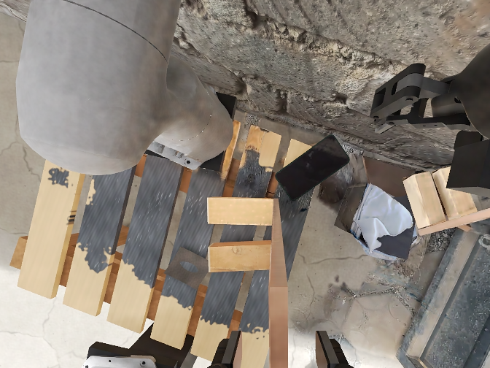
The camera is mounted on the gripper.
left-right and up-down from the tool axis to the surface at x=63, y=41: Left 16.4 centimetres, up 22.0 centimetres
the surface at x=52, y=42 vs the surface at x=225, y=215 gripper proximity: The surface at x=52, y=42
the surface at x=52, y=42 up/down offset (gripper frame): Up 21.9 centimetres
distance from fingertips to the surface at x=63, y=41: 27.6 centimetres
